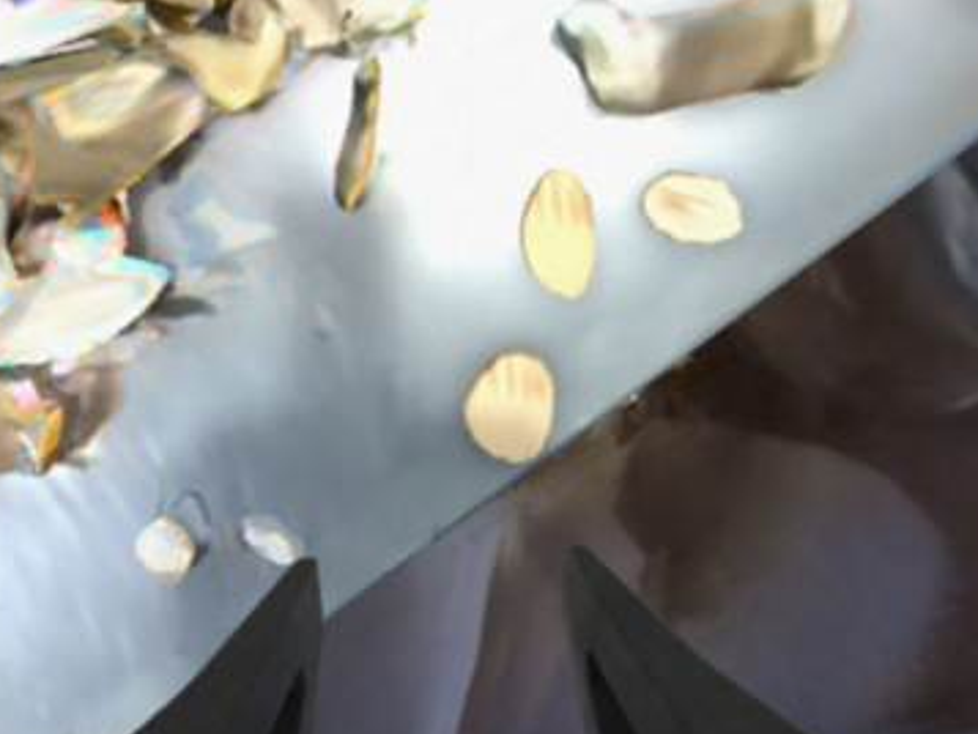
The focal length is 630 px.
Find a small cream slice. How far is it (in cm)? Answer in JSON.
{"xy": [675, 217], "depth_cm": 15.9}
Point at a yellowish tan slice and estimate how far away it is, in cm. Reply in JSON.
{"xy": [554, 217], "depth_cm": 15.8}
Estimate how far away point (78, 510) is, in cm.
17.5
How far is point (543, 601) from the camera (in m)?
0.557
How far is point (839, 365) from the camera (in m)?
0.494
